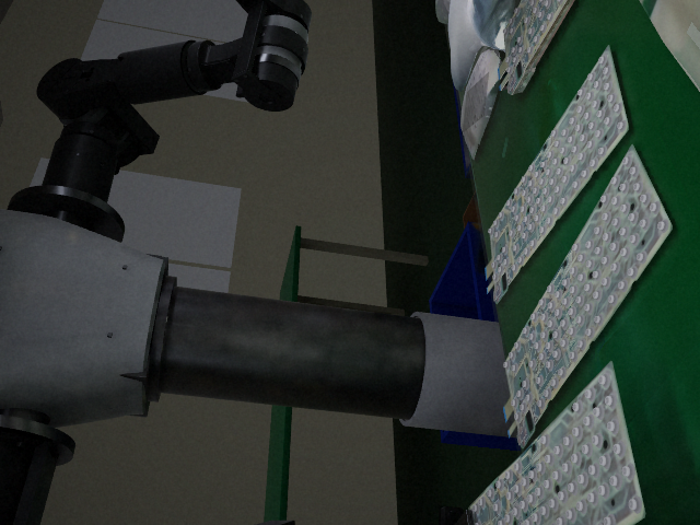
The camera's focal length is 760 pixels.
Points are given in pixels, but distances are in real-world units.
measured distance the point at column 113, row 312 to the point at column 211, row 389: 7.1 inches
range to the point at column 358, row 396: 43.8 inches
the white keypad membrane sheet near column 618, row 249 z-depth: 28.7 inches
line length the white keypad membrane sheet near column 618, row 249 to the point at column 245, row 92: 22.6 inches
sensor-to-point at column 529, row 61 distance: 39.4 inches
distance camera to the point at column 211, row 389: 42.9 inches
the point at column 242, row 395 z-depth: 43.4 inches
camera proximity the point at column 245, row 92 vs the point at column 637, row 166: the point at column 637, row 166
